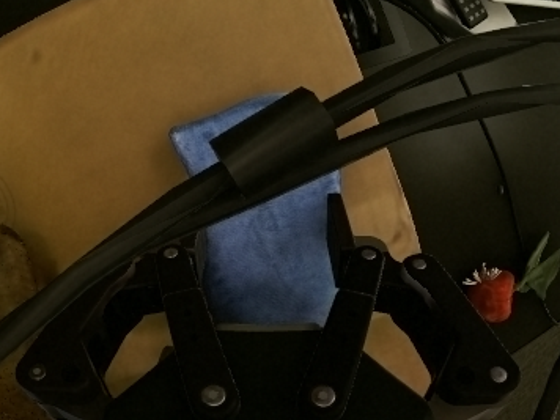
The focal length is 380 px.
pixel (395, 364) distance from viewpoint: 22.3 centimetres
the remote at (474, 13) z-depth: 41.2 centimetres
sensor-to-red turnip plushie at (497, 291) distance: 45.8 centimetres
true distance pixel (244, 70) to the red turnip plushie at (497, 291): 46.0 centimetres
